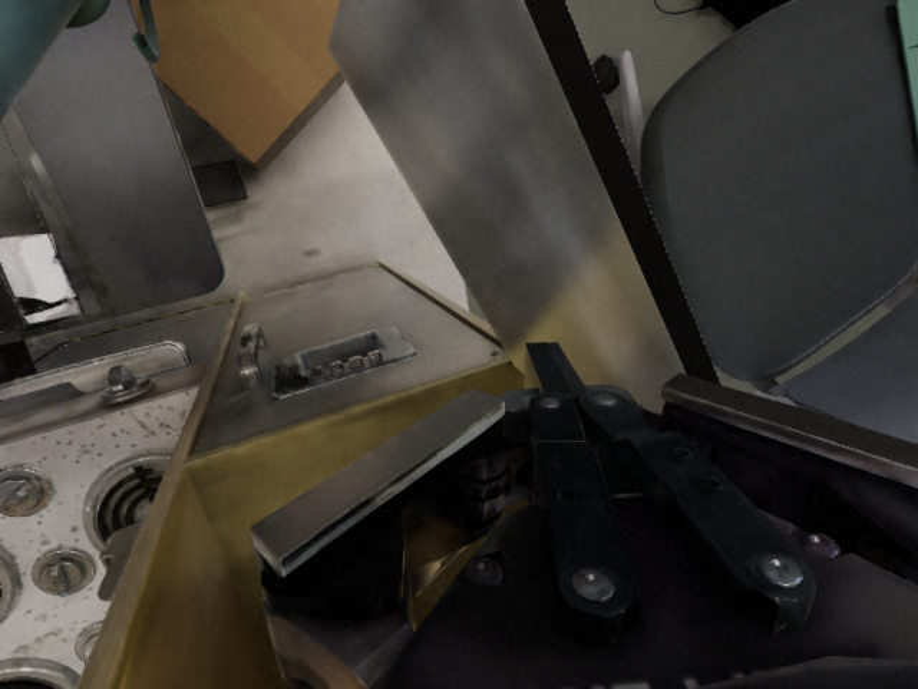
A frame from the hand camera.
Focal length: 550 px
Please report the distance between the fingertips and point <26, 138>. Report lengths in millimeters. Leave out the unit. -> 354
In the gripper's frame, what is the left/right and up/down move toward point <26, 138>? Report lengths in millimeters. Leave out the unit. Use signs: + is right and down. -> (-276, -58)
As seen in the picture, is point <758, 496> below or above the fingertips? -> below
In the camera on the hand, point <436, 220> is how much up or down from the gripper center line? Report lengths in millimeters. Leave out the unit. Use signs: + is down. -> -9
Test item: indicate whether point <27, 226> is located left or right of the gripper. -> left
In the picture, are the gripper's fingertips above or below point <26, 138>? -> below
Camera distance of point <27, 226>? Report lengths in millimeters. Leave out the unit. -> 341
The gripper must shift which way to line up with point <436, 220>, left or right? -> left
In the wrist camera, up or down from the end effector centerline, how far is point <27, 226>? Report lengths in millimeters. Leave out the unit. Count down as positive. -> -7
